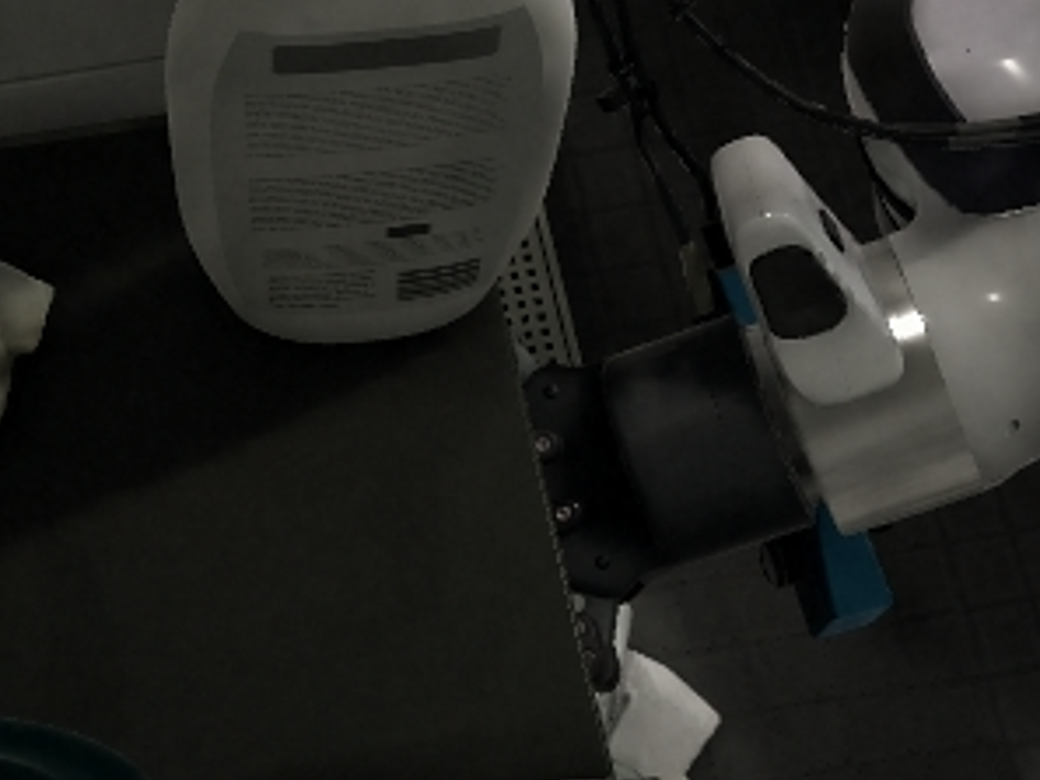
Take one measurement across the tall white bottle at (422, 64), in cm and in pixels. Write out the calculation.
Real size: about 10.1 cm
Endpoints: (165, 64), (573, 64)
Size in pixels = 573 - 165 = 408 px
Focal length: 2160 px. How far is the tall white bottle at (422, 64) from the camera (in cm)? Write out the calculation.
Distance from the camera = focal length * real size / size in pixels = 2160 * 10.1 / 408 = 53.5 cm
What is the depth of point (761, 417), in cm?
67.5
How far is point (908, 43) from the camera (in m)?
0.676
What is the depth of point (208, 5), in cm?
49.8
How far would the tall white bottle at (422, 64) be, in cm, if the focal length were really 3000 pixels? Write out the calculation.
Distance from the camera = focal length * real size / size in pixels = 3000 * 10.1 / 408 = 74.3 cm
